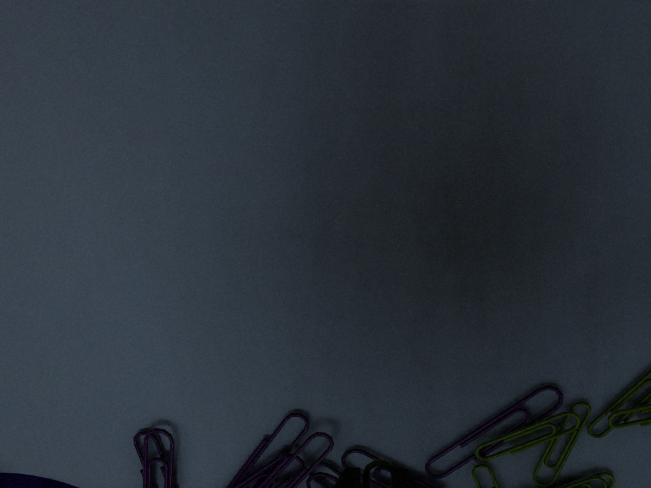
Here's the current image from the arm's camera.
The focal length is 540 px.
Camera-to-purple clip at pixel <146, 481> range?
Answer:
0.177m
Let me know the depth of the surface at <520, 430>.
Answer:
0.163m
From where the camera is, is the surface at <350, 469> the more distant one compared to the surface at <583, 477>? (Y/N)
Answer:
N
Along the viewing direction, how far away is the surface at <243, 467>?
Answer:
0.175m
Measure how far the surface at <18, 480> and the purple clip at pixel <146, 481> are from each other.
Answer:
0.046m
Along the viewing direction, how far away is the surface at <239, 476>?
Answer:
0.177m
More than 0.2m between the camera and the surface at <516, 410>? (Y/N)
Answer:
N
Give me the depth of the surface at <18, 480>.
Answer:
0.184m
